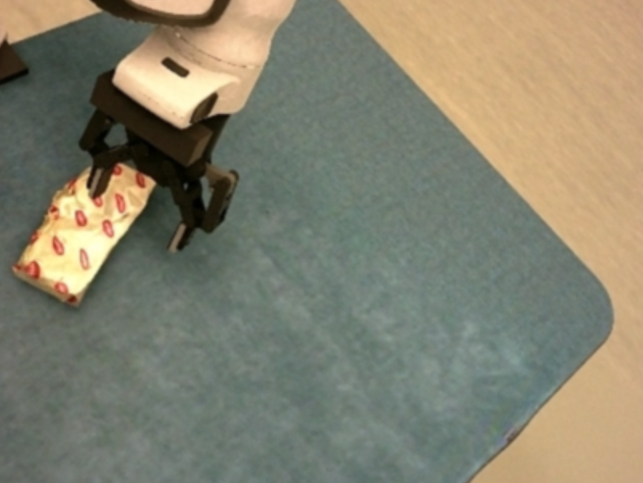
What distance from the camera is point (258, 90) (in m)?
0.846

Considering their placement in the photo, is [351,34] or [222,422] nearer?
[222,422]

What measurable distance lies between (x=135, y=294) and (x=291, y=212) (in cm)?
20.1

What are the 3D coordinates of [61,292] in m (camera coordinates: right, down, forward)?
(-0.249, 0.049, 0.643)

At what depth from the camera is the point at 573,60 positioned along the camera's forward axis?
2196mm

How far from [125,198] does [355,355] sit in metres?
0.293

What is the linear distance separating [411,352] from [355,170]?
235 mm

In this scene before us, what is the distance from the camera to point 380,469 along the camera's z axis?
2.224 feet

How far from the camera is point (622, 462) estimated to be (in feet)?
5.254

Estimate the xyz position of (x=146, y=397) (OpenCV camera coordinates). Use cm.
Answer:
(-16.9, 15.0, 64.6)

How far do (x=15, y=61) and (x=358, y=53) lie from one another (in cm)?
43.0

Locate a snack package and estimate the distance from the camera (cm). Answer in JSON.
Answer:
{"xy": [106, 219], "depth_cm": 68.5}

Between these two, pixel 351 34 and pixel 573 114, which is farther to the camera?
pixel 573 114

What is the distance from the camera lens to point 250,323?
2.323ft

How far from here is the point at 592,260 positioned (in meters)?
1.849

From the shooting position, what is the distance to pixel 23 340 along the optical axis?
0.637m

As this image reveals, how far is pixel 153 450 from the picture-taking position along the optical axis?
0.626m

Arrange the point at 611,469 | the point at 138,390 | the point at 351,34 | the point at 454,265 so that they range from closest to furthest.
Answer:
1. the point at 138,390
2. the point at 454,265
3. the point at 351,34
4. the point at 611,469
